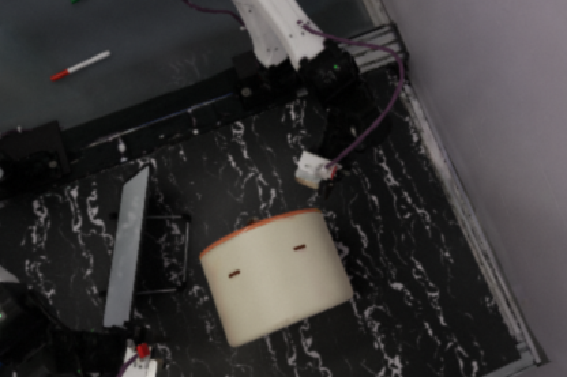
Question: I need the width of the cream drum.
(1) 23 cm
(2) 13 cm
Answer: 1

Question: Estimate the distance that separates the cream drum located at (266, 296) and the whiteboard located at (136, 203).
(1) 20 cm
(2) 33 cm
Answer: 2

Question: How far away does the cream drum sit from the point where this was shot?
(1) 55 cm
(2) 36 cm
(3) 83 cm
(4) 24 cm
Answer: 3

